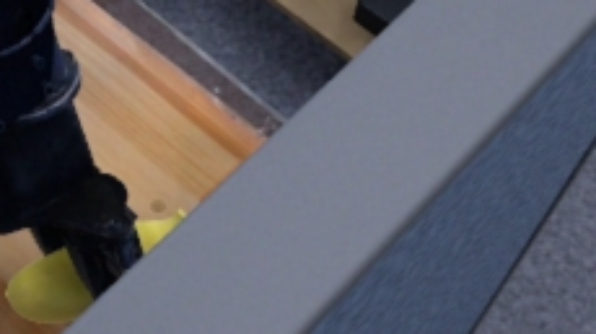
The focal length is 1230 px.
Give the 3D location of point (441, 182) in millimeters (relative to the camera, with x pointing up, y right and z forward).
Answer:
(-4, 38, 333)

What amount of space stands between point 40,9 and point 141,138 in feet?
0.631

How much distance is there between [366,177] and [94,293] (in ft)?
0.633

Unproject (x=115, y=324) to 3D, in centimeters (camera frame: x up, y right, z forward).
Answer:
(-3.9, -4.5, 30.0)

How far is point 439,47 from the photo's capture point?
354 mm

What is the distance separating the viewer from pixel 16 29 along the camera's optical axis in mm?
416

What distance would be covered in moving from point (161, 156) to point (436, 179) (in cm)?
28.3

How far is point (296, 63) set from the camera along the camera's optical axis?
136.6cm

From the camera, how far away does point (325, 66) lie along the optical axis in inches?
53.90

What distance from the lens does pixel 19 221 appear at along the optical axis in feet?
1.502

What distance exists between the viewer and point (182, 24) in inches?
54.07

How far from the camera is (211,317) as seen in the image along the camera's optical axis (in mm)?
304

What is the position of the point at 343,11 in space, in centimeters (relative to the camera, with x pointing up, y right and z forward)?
(16.4, 4.7, 129.9)

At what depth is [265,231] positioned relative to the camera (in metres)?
0.318

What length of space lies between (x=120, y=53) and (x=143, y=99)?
3.1 centimetres

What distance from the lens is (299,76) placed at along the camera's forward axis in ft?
4.455
